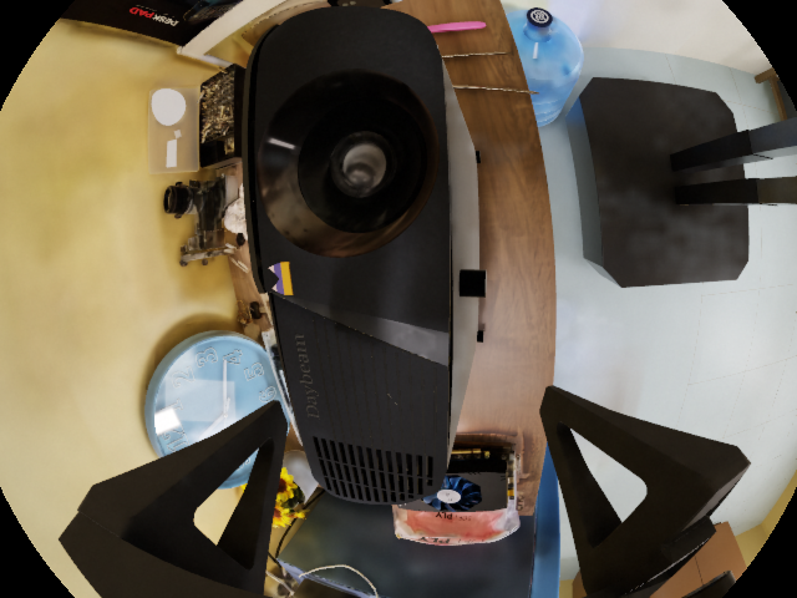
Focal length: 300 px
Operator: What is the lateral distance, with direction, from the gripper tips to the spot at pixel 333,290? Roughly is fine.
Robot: Left by 4 cm
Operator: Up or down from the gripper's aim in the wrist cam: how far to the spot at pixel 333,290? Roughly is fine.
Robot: Up by 3 cm
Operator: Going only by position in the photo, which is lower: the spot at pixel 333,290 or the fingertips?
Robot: The fingertips
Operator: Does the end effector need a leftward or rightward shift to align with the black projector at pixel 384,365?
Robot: Left
